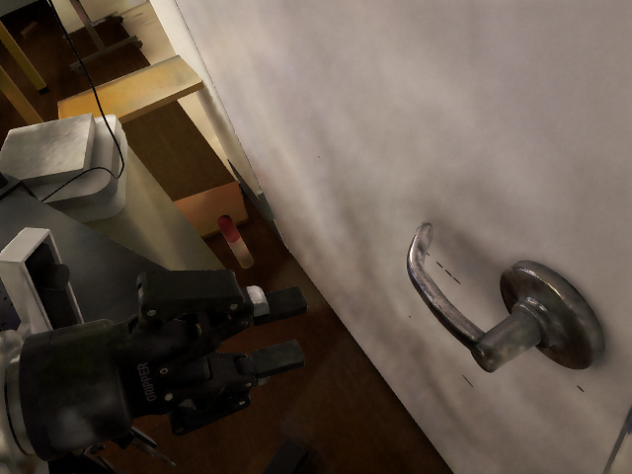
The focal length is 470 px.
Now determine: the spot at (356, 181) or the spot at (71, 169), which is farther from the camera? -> the spot at (71, 169)
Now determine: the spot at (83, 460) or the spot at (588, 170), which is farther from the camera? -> the spot at (83, 460)
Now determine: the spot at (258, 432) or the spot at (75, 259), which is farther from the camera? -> the spot at (258, 432)
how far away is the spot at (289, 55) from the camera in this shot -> 590 millimeters
